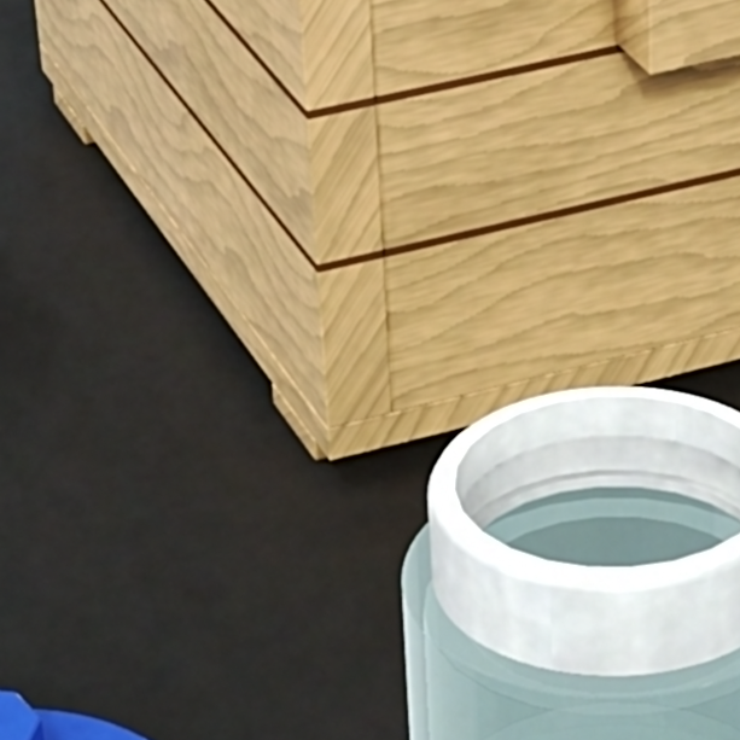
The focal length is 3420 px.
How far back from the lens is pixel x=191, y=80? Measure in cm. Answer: 56.5 cm
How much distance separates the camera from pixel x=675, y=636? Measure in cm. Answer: 41.6 cm
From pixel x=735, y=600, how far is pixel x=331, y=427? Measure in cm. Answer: 13.1 cm
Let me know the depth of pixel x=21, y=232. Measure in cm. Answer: 62.0 cm
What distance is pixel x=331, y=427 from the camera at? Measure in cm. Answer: 53.7 cm
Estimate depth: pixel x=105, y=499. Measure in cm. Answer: 54.2 cm
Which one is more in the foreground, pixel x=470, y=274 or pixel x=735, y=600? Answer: Pixel x=735, y=600
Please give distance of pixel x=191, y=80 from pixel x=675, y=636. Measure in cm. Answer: 18.2 cm
